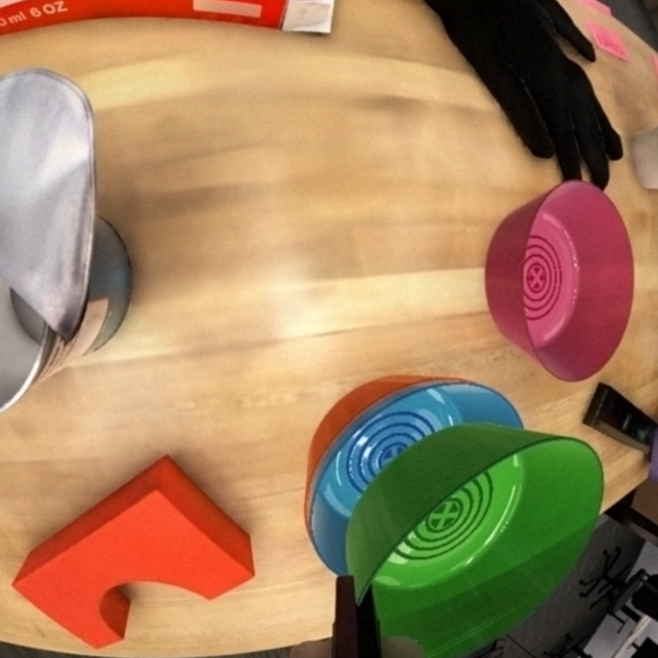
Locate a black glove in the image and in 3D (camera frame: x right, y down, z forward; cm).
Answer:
(503, 11), at (11.6, -21.5, 15.9)

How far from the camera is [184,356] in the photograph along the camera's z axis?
172mm

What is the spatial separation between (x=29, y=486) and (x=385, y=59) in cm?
33.4

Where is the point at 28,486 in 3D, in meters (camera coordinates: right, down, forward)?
(-0.185, 0.095, 0.155)

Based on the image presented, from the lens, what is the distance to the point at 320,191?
0.176 metres

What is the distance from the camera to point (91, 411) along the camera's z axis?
162 mm

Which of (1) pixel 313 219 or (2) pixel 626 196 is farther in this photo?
(2) pixel 626 196

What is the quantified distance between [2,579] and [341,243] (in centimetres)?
35.5

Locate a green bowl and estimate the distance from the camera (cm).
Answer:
(462,507), 15.1 cm

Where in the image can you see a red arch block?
(128, 530)

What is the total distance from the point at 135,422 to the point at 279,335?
91mm

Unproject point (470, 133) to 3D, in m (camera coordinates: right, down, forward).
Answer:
(0.087, -0.122, 0.192)

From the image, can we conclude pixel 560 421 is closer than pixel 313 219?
No

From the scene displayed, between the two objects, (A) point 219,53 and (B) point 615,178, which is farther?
(B) point 615,178

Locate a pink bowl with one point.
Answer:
(559,306)

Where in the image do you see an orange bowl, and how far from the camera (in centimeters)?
(346,407), 16.7 centimeters

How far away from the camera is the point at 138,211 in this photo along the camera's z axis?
0.509ft

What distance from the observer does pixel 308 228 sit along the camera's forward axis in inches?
7.01

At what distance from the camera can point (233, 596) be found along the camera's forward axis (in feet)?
0.659

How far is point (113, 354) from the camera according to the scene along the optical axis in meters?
0.162

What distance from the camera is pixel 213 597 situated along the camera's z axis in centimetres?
15.7

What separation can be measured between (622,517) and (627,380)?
0.920 metres
